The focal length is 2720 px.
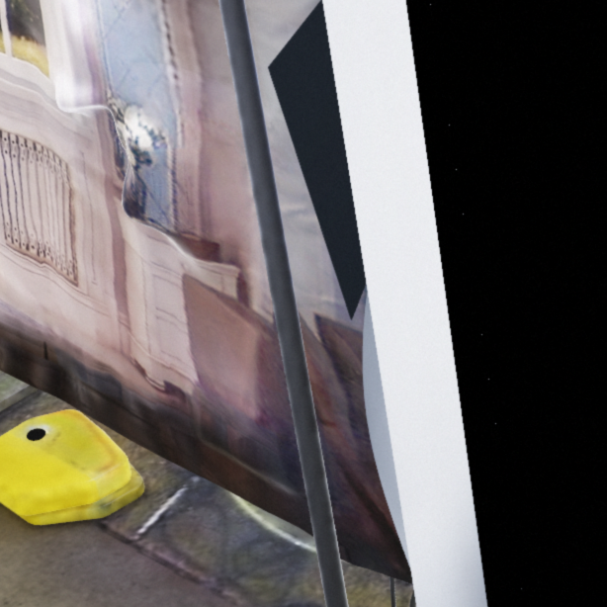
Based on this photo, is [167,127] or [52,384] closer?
[167,127]

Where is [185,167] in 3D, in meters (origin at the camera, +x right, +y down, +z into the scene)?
(-0.135, -0.156, 3.120)

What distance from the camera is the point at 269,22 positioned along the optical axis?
9.455 ft

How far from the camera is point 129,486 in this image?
4659 millimetres

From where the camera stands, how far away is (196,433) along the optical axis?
342.9 centimetres

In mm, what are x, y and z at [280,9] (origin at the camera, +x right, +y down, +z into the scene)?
(-24, -308, 2853)

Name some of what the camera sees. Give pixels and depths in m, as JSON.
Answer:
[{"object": "yellow block", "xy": [30, 460], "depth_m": 4.676}]

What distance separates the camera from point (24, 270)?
353.7 centimetres

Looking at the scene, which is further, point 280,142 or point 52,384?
point 52,384

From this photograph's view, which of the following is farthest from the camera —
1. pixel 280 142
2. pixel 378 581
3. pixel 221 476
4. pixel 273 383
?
pixel 378 581

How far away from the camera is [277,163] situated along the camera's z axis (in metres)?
3.017

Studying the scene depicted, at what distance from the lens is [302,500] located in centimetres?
332.2

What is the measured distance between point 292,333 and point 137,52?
381mm

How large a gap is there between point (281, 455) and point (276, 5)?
25.70 inches

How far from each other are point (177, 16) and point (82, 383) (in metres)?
0.715

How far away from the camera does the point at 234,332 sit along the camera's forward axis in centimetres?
324.2

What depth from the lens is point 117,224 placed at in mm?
3326
